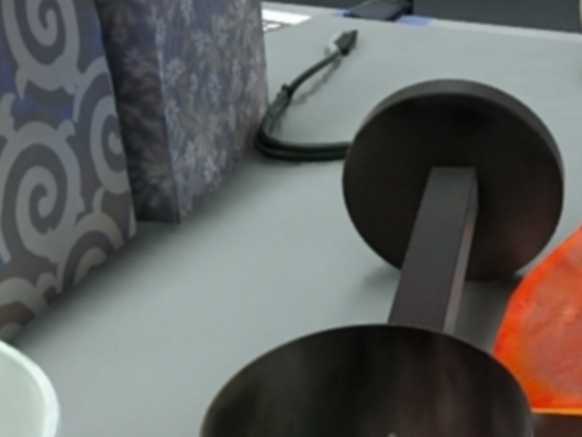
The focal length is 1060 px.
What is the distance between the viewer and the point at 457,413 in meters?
0.254

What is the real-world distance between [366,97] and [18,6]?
0.245 metres

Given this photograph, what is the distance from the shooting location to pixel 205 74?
435mm

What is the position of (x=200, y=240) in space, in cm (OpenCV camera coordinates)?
(-3.3, 0.8, 40.7)

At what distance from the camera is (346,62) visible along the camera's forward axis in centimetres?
61.5

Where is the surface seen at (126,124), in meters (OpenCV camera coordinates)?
(-0.061, -0.035, 0.412)

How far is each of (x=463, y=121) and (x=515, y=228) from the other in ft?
0.137

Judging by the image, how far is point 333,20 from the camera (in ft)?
2.297

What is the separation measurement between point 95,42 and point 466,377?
0.202 m

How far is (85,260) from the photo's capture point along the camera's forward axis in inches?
15.12

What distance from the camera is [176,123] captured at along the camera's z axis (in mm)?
413

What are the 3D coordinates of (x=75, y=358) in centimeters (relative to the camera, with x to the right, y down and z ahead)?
(-6.5, 4.3, 33.3)

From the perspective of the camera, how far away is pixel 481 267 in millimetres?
354

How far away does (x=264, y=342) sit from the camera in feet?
1.092

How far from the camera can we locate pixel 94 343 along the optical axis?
1.117 ft
